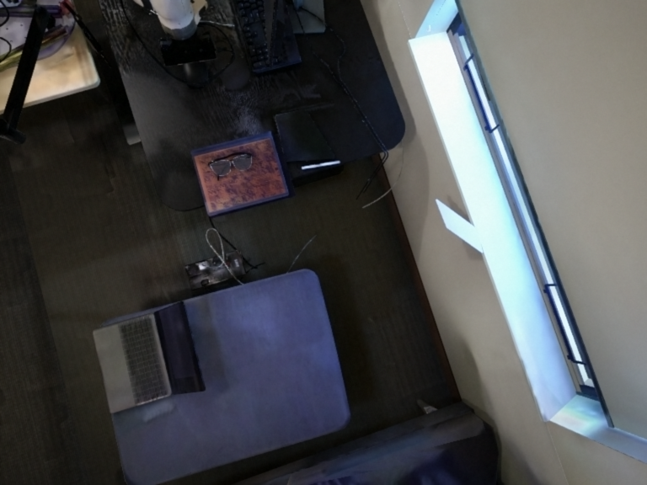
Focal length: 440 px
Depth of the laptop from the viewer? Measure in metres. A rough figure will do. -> 1.5
